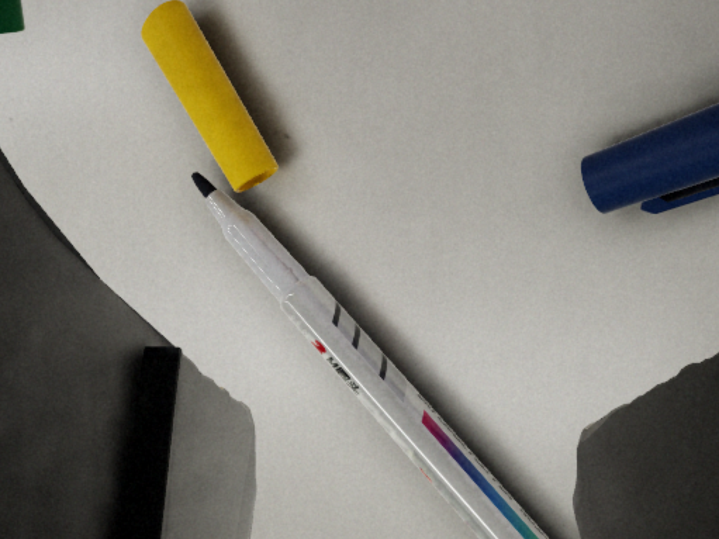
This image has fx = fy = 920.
- Given the yellow pen cap at pixel x=175, y=20 and the blue pen cap at pixel x=654, y=159, return the one farther from the camera.
- The yellow pen cap is further.
- How far is the white pen at pixel x=348, y=355 from where the picture was taken?
- About 19.2 centimetres.
- camera to the spot at x=214, y=470 distance pls
- Close to 7.6 centimetres.
- Which is farther out, the spot at x=135, y=197 or the spot at x=180, y=54?
- The spot at x=135, y=197, I'd say.
